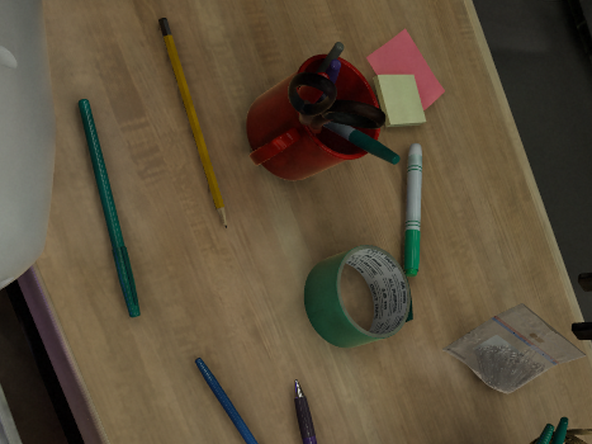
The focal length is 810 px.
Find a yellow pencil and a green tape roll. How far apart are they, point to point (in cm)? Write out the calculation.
Yellow pencil: pixel (166, 37), depth ≈ 65.5 cm
Green tape roll: pixel (326, 288), depth ≈ 67.9 cm
Difference in the image plane ≈ 23.9 cm
Depth difference = 67.9 - 65.5 = 2.4 cm
Distance = sqrt(difference in the image plane^2 + depth difference^2) = sqrt(23.9^2 + 2.4^2) = 24.0 cm
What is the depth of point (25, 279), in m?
0.579
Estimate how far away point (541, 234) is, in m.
0.935
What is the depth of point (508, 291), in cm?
88.1
